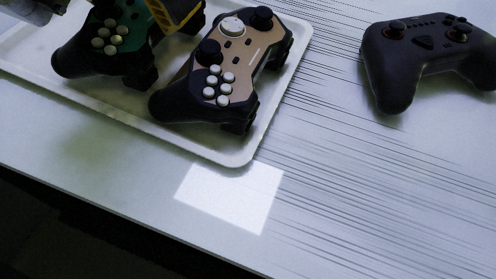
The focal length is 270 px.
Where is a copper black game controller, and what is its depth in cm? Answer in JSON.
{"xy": [219, 97], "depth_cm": 21.0}
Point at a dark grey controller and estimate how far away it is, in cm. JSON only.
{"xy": [435, 46], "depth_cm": 26.4}
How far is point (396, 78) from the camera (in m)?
0.248
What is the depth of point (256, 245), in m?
0.204
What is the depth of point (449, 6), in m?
0.385
